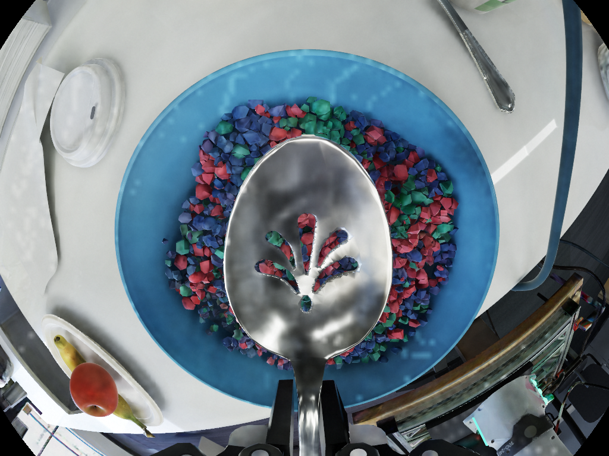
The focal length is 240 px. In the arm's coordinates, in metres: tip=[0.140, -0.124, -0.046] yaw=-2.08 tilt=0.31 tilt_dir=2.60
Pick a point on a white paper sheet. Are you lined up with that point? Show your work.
White paper sheet: at (31, 241)
Going straight down, the gripper lands at: (308, 333)
Error right in the image: about -0.330 m
Error up in the image: about 0.031 m
Image right, in the arm's axes = (cos(yaw), sin(yaw)) = (cos(-2.08), sin(-2.08)) = (-0.487, -0.873)
Image up, in the arm's axes = (-sin(yaw), cos(yaw)) = (0.873, -0.487)
Move = error right * image right + error up * image up = -0.330 * (-0.487, -0.873) + 0.031 * (0.873, -0.487) = (0.188, 0.273) m
Target = tip + move = (0.140, -0.124) + (0.188, 0.273) = (0.328, 0.149) m
Distance to move = sqrt(0.188^2 + 0.273^2) = 0.331 m
Lined up (within 0.02 m)? 0.331 >= 0.02, so no
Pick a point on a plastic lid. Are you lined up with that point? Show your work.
Plastic lid: at (71, 122)
Going straight down, the gripper lands at: (308, 333)
Error right in the image: about -0.182 m
Error up in the image: about 0.139 m
Image right, in the arm's axes = (cos(yaw), sin(yaw)) = (cos(-2.08), sin(-2.08)) = (-0.487, -0.873)
Image up, in the arm's axes = (-sin(yaw), cos(yaw)) = (0.873, -0.487)
Move = error right * image right + error up * image up = -0.182 * (-0.487, -0.873) + 0.139 * (0.873, -0.487) = (0.210, 0.091) m
Target = tip + move = (0.140, -0.124) + (0.210, 0.091) = (0.350, -0.033) m
Distance to move = sqrt(0.210^2 + 0.091^2) = 0.229 m
Lined up (within 0.02 m)? 0.229 >= 0.02, so no
